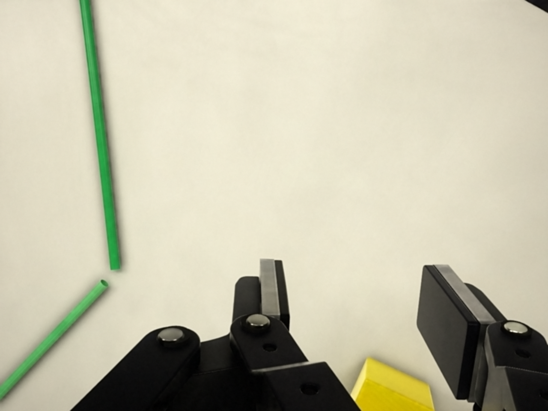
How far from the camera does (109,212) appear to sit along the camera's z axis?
444mm

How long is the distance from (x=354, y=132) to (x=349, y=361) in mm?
174

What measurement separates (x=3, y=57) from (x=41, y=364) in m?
0.266

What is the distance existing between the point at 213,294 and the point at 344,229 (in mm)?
117

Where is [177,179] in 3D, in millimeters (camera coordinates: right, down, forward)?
(-78, -21, 440)

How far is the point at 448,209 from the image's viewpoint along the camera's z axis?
0.399 metres

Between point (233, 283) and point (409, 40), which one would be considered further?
point (233, 283)

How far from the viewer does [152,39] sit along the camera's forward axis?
1.443ft

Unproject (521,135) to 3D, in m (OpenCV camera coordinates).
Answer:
(0.175, -0.050, 0.387)

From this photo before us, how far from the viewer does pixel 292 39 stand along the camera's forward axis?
41.7 cm

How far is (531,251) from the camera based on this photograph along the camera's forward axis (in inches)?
15.28

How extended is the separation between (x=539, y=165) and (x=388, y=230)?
0.115m

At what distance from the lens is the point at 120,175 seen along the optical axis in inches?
17.69

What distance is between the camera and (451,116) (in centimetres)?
39.6

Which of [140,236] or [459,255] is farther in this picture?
[140,236]

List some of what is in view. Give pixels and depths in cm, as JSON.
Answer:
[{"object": "green straw", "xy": [31, 360], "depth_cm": 46.3}]

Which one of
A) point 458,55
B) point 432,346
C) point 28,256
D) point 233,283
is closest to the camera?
point 432,346

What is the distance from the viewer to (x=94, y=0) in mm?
449
